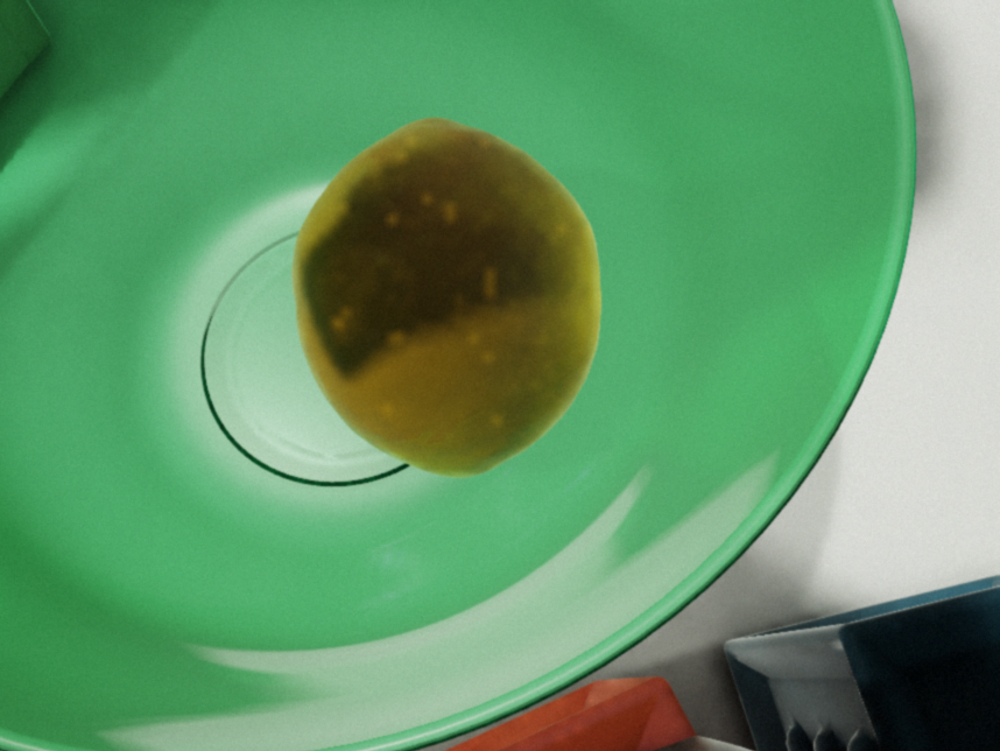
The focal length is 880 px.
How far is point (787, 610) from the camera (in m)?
0.168
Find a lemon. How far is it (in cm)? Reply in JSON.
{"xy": [431, 265], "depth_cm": 13.4}
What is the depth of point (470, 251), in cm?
13.4
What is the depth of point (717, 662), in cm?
16.6
